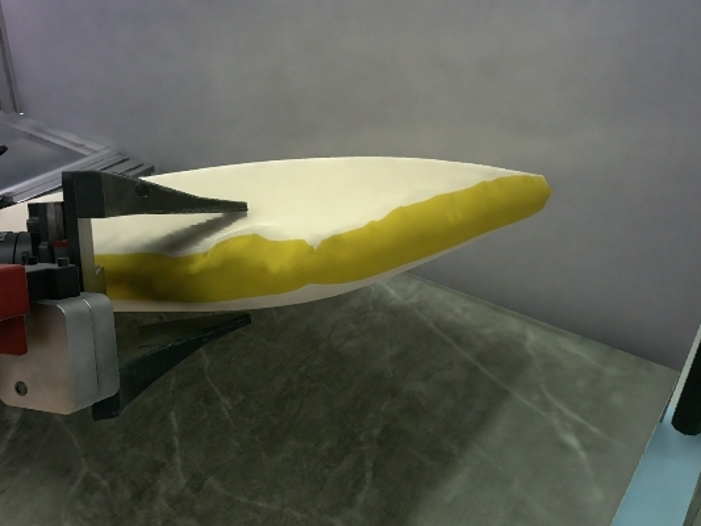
(1) Which of the spot at (116, 258) and the spot at (345, 416) is at the greater distance from the camera? Use a full sentence.
Solution: Measured from the camera, the farther of the spot at (116, 258) and the spot at (345, 416) is the spot at (345, 416).
(2) Which of the spot at (182, 351) and the spot at (237, 466) is at the greater distance from the camera? Use a full sentence.
Solution: Measured from the camera, the farther of the spot at (182, 351) and the spot at (237, 466) is the spot at (237, 466).
(3) Which of the spot at (121, 488) and the spot at (587, 397) is at the greater distance from the camera? Use a full sentence.
Solution: Measured from the camera, the farther of the spot at (121, 488) and the spot at (587, 397) is the spot at (587, 397).
(4) What distance separates the spot at (479, 430) from the camera? Use a full sentence.
Solution: In camera coordinates, the spot at (479, 430) has a depth of 63.4 cm.
(5) Let me check the distance from the spot at (182, 351) to the spot at (116, 258). Use a full sentence.
Solution: Measured point to point, the spot at (182, 351) and the spot at (116, 258) are 8.0 cm apart.
(6) How far is the spot at (479, 430) to the spot at (345, 416)? Use a full sentence.
Solution: The distance separating the spot at (479, 430) and the spot at (345, 416) is roughly 11.4 cm.
(7) Not the pixel distance, the real one: how far is the spot at (237, 466) from the spot at (121, 488)? Use a full sentence.
Solution: The spot at (237, 466) and the spot at (121, 488) are 8.8 cm apart.
